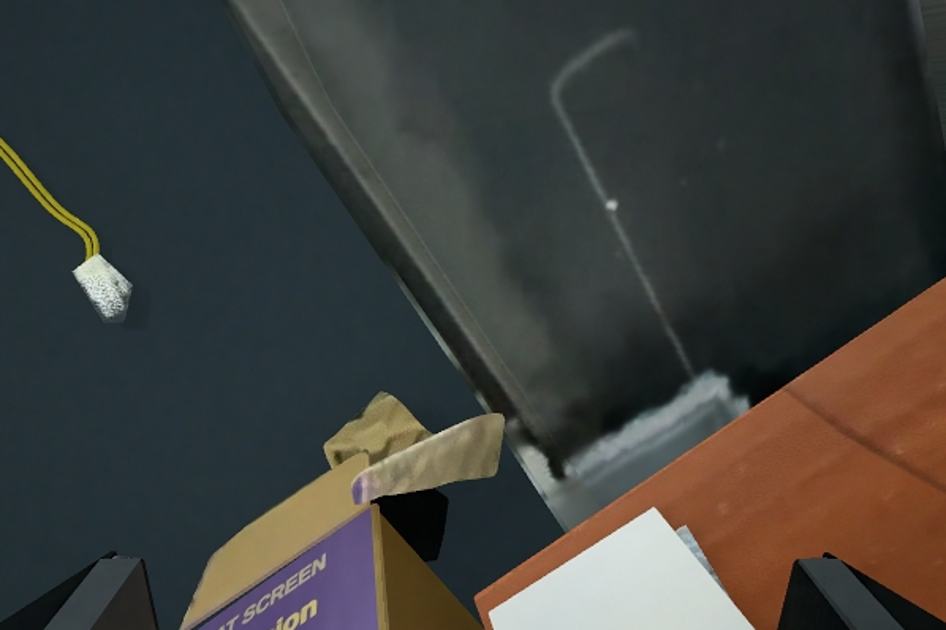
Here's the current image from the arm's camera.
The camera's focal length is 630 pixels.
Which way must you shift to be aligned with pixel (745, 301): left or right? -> right
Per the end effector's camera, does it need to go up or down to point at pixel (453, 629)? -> down
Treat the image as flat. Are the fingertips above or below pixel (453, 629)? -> above
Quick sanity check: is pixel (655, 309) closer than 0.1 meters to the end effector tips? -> no
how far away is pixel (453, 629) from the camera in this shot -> roughly 0.338 meters
